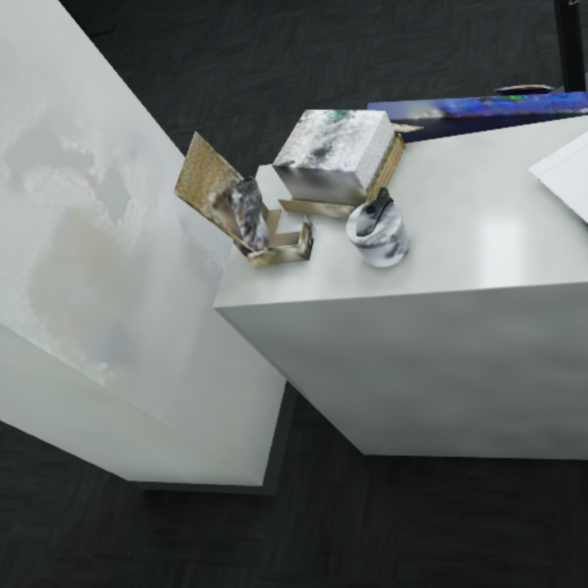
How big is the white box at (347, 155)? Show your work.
Real size ≈ 25.9 cm
Edge pixels: (281, 148), (385, 159)
Size in the image = sqrt((385 - 281)^2 + (159 - 148)^2) = 105 px
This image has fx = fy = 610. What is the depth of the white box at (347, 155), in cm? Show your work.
Distance = focal length * real size / size in the image = 610 * 25.9 / 105 = 150.5 cm
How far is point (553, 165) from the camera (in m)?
1.317
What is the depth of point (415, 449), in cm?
212.4
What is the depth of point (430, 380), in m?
1.638
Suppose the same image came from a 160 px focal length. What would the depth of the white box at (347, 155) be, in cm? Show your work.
Distance = focal length * real size / size in the image = 160 * 25.9 / 105 = 39.5 cm
